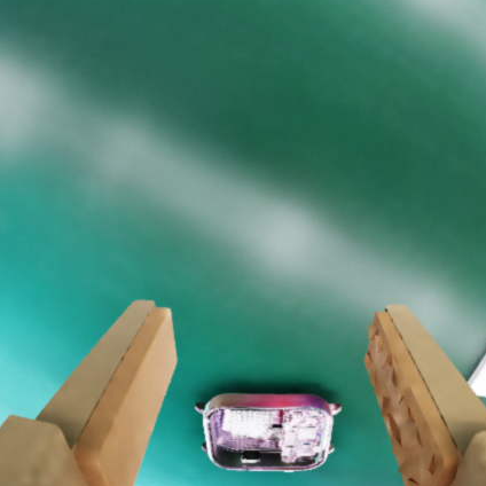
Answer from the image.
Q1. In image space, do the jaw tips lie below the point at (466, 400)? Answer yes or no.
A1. No.

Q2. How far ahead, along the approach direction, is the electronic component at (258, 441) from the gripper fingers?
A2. I'd say 4.0 centimetres.

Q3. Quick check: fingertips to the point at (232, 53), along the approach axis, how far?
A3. About 4.2 centimetres.

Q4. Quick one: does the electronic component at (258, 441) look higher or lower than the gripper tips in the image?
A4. The electronic component at (258, 441) is lower in the image.

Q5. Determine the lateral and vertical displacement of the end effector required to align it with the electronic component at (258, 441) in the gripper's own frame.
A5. The gripper should go 0.5 centimetres to the left and 7.4 centimetres down.

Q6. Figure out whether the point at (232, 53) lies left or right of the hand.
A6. Hmm, left.

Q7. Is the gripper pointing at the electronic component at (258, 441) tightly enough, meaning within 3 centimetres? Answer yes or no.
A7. No.

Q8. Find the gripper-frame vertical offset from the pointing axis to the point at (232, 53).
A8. For the arm to point straight at the point at (232, 53), its up/down shift in the tool frame is 5.7 centimetres up.

